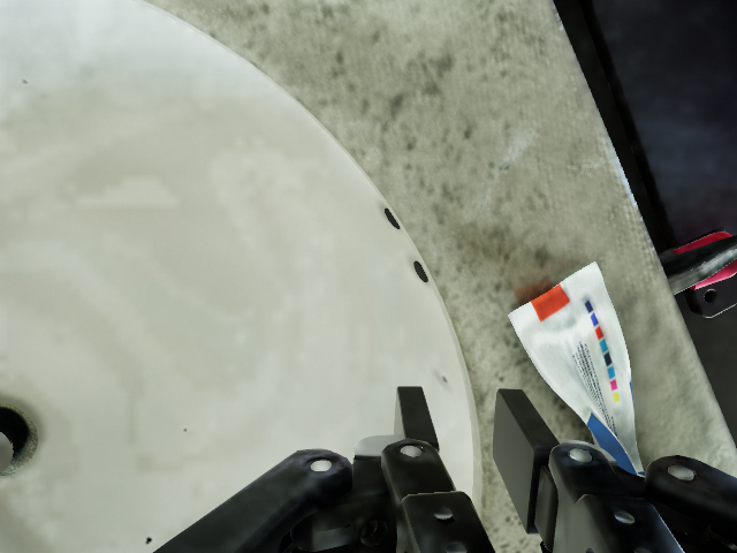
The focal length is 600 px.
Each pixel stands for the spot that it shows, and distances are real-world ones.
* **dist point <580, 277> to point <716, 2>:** 21.6 cm.
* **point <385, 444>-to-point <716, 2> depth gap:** 22.0 cm.
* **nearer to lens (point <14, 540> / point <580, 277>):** Point <580, 277>.
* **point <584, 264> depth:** 27.4 cm.
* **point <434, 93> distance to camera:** 24.8 cm.
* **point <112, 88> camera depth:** 30.9 cm.
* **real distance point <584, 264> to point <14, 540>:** 40.6 cm.
